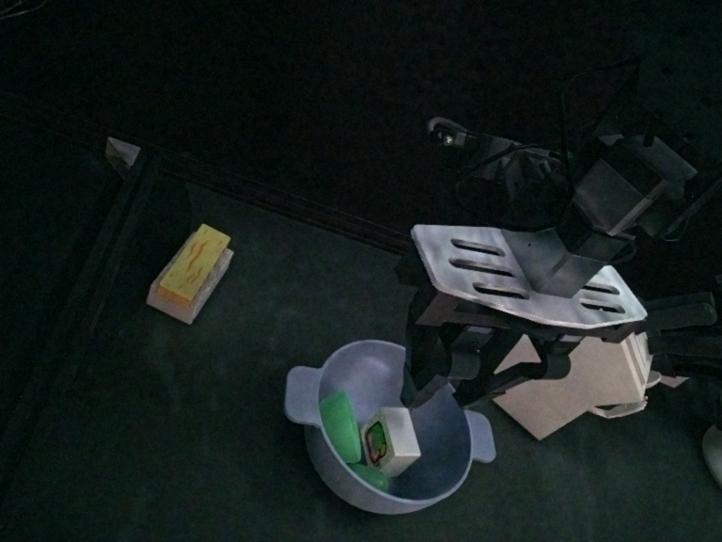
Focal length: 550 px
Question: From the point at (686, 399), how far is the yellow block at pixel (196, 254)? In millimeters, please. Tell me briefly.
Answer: My estimate is 580 mm.

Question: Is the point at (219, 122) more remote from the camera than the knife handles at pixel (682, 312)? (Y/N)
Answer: Y.

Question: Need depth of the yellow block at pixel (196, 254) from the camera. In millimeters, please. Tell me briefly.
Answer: The yellow block at pixel (196, 254) sits about 409 mm away.

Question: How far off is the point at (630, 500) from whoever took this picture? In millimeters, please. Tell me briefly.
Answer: Maybe 489 mm.

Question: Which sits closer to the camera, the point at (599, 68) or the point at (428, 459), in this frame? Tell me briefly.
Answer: The point at (599, 68) sits closer.

